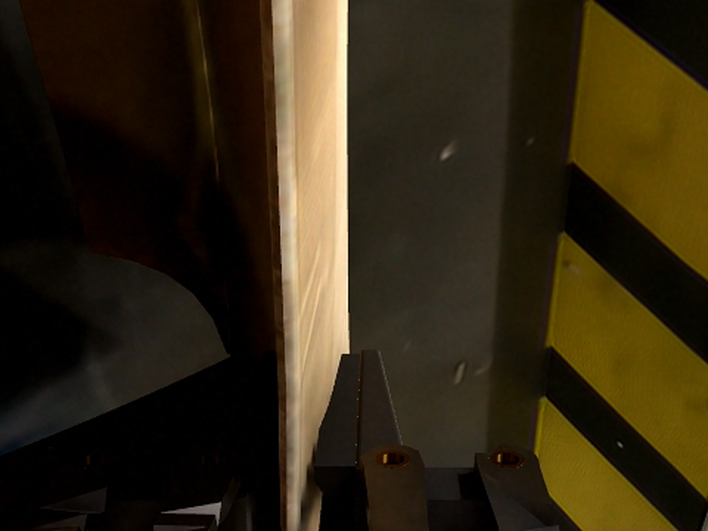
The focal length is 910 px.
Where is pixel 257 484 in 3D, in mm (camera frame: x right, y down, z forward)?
(-18, 40, 166)

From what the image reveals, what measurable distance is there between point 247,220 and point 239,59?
10.3cm

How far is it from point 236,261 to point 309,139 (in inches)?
15.19

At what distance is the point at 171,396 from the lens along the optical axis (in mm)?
562

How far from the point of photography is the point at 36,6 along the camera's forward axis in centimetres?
51.1

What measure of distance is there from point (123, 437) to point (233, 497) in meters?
0.414

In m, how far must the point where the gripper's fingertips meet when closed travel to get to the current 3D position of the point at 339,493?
0.052

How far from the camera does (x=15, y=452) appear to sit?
0.537m

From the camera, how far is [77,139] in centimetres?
57.6

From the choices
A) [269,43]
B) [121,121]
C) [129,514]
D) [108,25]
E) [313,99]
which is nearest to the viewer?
[269,43]

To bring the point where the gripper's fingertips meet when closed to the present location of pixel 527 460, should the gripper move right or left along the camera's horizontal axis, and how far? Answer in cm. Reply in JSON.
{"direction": "right", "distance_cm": 3.7}

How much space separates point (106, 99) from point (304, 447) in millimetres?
430

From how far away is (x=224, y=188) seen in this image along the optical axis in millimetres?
478

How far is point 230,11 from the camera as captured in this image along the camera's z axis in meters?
0.352

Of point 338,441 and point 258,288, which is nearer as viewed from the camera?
point 338,441

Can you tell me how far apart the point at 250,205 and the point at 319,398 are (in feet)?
0.875

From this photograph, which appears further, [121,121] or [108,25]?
[121,121]

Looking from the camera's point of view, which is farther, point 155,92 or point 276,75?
point 155,92

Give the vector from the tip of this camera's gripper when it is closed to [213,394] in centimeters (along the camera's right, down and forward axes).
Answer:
(-7.9, 4.8, 34.4)

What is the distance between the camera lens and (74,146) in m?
0.581

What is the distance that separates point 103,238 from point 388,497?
0.526 meters

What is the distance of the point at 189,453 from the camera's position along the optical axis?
159 millimetres

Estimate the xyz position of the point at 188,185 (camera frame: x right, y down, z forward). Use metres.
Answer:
(-0.099, -0.048, 0.543)

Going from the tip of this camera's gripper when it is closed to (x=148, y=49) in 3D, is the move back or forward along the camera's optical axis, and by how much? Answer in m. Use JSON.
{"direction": "forward", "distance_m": 0.280}

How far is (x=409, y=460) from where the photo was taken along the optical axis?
6.11 inches

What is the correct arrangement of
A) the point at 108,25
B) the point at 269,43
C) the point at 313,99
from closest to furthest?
1. the point at 269,43
2. the point at 313,99
3. the point at 108,25

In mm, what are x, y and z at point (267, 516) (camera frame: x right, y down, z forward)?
(-16, 47, 168)
